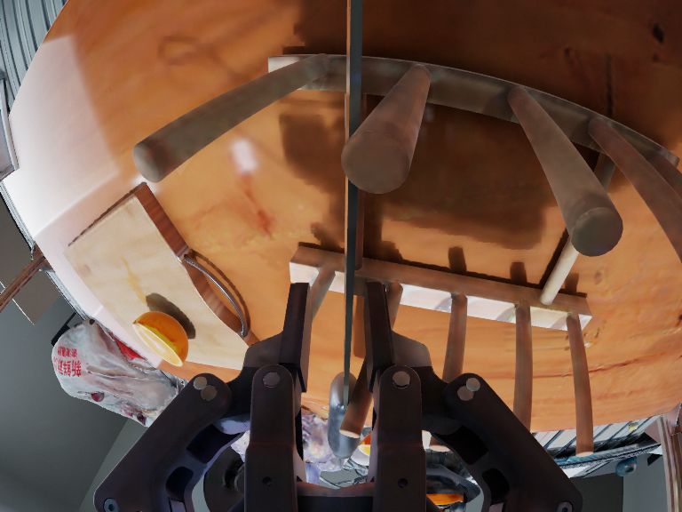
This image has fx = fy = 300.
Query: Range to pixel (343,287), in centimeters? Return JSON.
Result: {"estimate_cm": 19.2}
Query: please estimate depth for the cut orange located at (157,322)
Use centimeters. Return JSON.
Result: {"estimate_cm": 27.0}
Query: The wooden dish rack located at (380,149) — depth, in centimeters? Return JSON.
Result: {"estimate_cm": 3.9}
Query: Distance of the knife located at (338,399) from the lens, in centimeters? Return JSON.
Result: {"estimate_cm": 13.4}
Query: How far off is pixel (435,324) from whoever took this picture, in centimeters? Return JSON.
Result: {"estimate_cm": 21.9}
